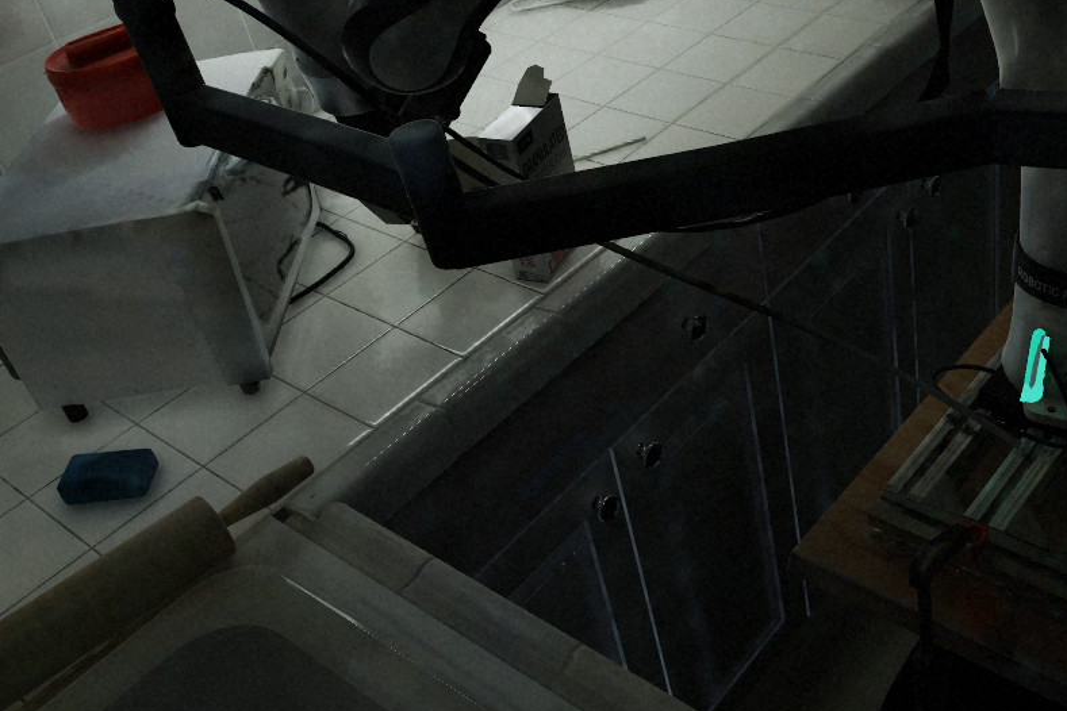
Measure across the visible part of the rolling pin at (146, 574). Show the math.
Real size ≈ 5.5 cm
Edge pixels: (124, 540), (164, 600)
Size in pixels = sqrt((164 - 124)^2 + (600 - 540)^2) = 72 px
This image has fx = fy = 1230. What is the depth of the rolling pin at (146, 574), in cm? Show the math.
Distance = focal length * real size / size in pixels = 1230 * 5.5 / 72 = 94.0 cm
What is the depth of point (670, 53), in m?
1.643
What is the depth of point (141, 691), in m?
0.899
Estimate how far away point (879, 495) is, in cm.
112.8
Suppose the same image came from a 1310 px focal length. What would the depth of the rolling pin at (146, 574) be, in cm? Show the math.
Distance = focal length * real size / size in pixels = 1310 * 5.5 / 72 = 100.1 cm
